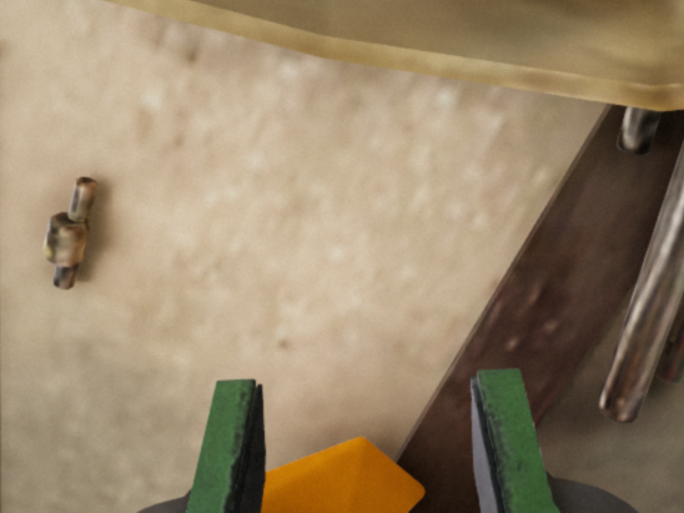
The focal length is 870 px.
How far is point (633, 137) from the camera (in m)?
0.25
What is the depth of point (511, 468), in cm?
12.9
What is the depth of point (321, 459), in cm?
28.1
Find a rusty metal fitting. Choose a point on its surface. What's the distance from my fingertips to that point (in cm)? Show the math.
Where the fingertips would meet: at (367, 421), depth ~ 15.9 cm
Rusty metal fitting: at (71, 225), depth ~ 27.2 cm
Ahead = object depth - fingertip depth = 27.2 - 15.9 = 11.3 cm
Right of the fingertips ~ -9.0 cm
Down from the fingertips ~ -3.4 cm
Straight-line distance = sqrt(ahead**2 + right**2 + down**2) = sqrt(11.3**2 + (-9.0)**2 + (-3.4)**2) = 14.8 cm
